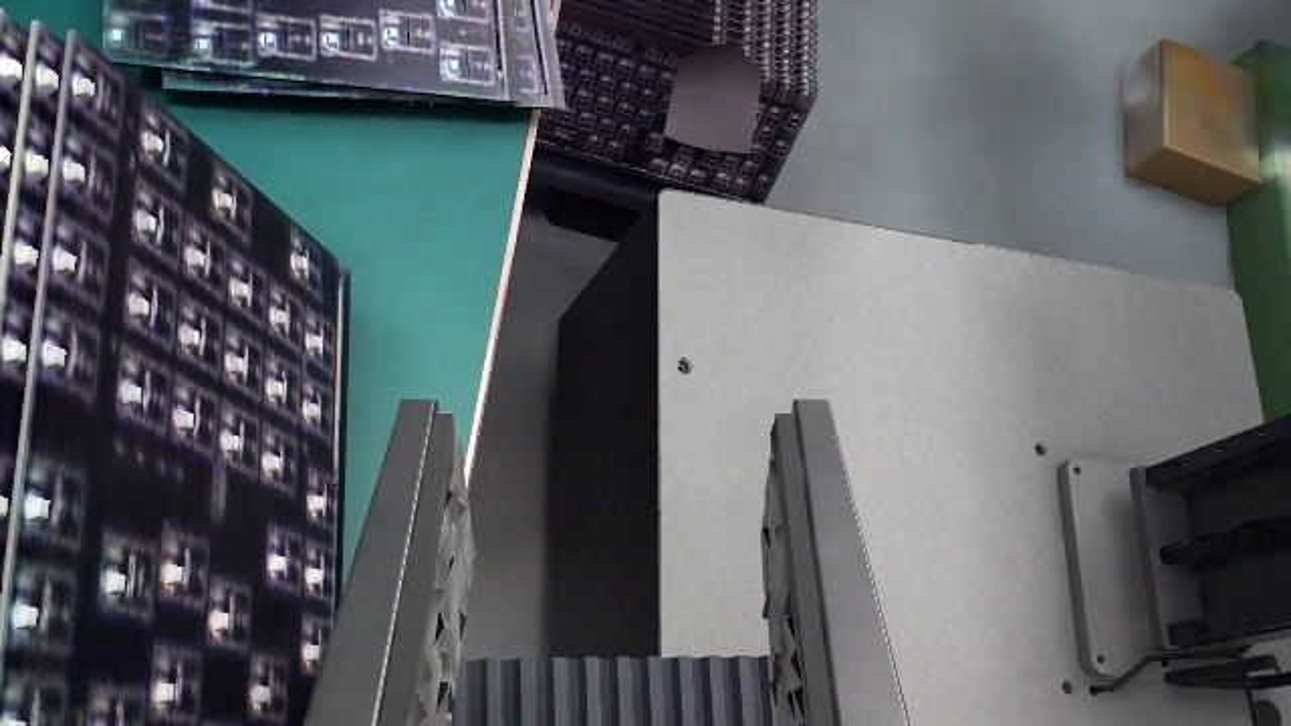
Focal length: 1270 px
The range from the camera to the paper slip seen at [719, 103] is 43.0 in.
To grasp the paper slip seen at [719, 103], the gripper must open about 3.0 in.
